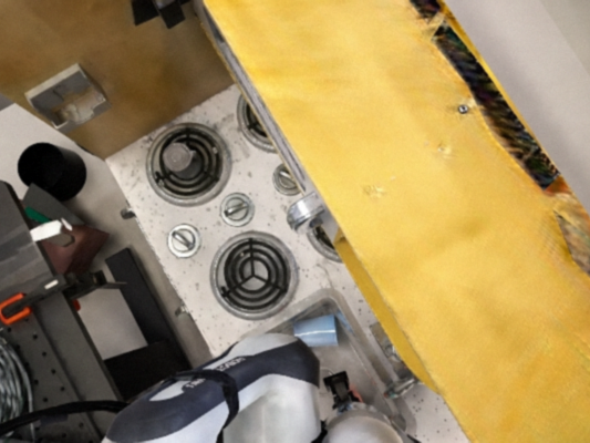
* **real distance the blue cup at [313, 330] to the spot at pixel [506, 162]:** 49.6 centimeters.
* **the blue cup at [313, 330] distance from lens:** 89.6 centimeters.
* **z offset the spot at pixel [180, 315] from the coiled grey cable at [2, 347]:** 21.1 centimeters.
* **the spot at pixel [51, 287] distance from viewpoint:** 71.0 centimeters.
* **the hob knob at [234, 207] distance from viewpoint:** 88.1 centimeters.
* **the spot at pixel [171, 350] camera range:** 134.3 centimeters.
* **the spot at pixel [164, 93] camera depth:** 82.6 centimeters.
